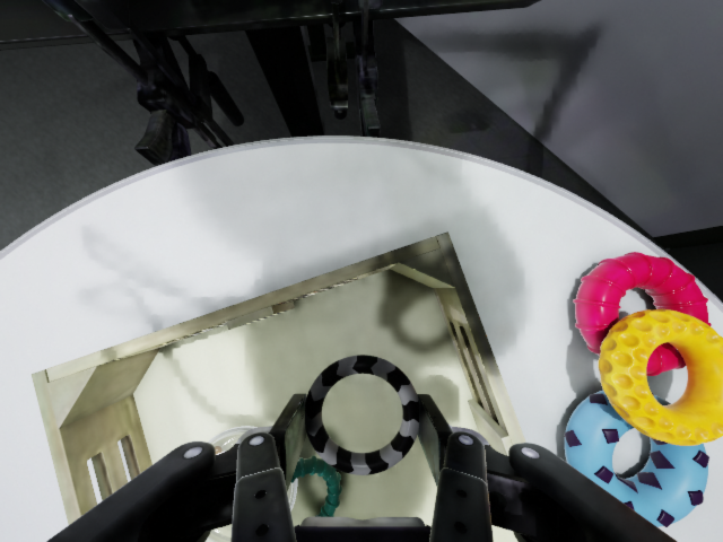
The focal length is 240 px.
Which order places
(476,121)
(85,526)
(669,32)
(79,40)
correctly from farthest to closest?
(476,121) > (669,32) > (79,40) > (85,526)

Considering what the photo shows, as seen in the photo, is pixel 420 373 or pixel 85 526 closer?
pixel 85 526

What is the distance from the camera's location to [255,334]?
20.2 centimetres

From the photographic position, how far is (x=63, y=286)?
20.9cm

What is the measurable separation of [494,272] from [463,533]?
0.638ft

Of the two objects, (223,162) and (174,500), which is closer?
(174,500)

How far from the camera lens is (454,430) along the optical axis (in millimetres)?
98

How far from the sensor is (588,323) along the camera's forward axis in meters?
0.189

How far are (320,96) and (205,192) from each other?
4.733 ft

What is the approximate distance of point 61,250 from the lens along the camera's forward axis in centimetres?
21.1

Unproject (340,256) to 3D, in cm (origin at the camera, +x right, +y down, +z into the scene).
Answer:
(-1.8, -1.2, 21.1)

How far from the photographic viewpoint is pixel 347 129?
1330mm

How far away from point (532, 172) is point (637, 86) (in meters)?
0.452

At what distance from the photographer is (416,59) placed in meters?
1.363

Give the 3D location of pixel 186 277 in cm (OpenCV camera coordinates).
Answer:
(-15.1, 0.5, 21.0)

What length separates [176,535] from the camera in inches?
2.80

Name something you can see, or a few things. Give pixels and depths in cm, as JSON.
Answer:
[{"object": "yellow ring", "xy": [698, 400], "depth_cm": 16.4}, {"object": "red ring", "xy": [589, 300], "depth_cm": 18.8}]

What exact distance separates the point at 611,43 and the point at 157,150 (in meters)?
1.459
